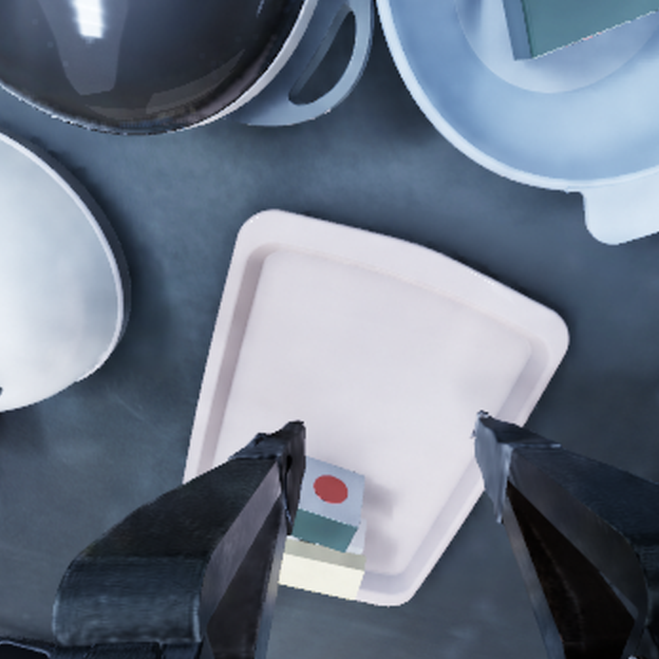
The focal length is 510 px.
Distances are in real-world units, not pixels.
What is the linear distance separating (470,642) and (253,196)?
0.32 metres

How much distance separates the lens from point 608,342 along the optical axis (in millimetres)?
219

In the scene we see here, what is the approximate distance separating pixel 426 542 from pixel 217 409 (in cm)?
14.1

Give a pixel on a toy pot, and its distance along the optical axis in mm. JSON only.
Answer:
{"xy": [323, 12], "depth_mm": 142}

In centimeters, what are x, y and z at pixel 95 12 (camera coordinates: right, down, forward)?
(-5.5, -7.5, 13.3)

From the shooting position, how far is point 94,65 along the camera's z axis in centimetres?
13.9

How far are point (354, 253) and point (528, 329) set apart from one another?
8.0 cm

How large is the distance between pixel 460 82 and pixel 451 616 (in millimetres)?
310

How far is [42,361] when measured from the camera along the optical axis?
0.687ft

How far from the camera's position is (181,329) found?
252 mm

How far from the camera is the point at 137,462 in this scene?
11.67 inches

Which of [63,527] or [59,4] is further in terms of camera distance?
[63,527]

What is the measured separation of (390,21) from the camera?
0.14 m

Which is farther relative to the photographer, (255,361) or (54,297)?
(255,361)

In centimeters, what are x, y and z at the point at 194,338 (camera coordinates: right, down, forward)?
(-6.3, 0.6, 25.3)

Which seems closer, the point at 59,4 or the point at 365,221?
the point at 59,4

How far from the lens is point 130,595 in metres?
0.07

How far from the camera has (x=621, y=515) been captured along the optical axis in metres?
0.07
